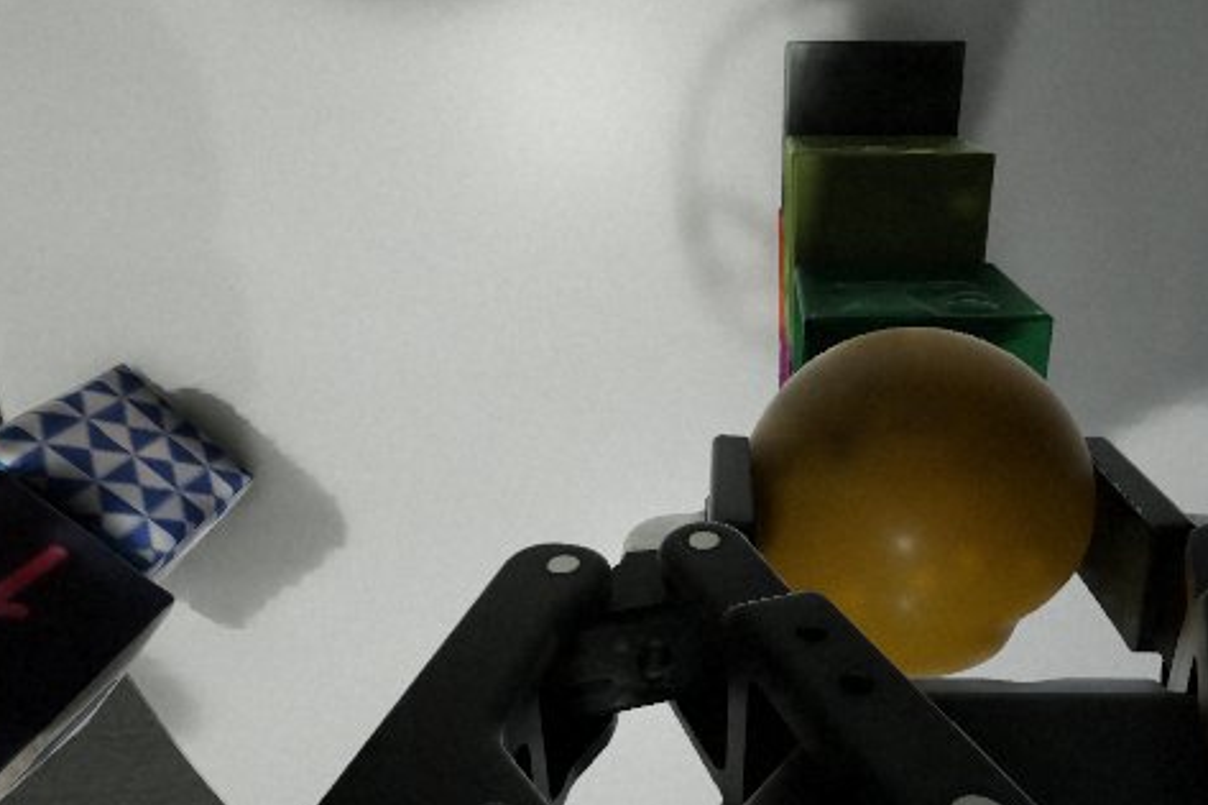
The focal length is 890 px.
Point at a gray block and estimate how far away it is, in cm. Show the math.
Position in the image: (900, 70)
Endpoints: (782, 129), (957, 129)
Apparent size = 957 - 782 = 175 px
Real size ≈ 5.5 cm
Depth = focal length · real size / apparent size = 890 · 5.5 / 175 = 28.0 cm
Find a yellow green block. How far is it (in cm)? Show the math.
Position in the image: (884, 182)
Endpoints: (784, 240), (987, 240)
Apparent size = 987 - 784 = 203 px
Real size ≈ 5.5 cm
Depth = focal length · real size / apparent size = 890 · 5.5 / 203 = 24.1 cm
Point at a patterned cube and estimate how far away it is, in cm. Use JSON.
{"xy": [128, 474], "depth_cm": 35.0}
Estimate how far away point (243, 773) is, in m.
0.472
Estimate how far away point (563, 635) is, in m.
0.107
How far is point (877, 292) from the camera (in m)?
0.222
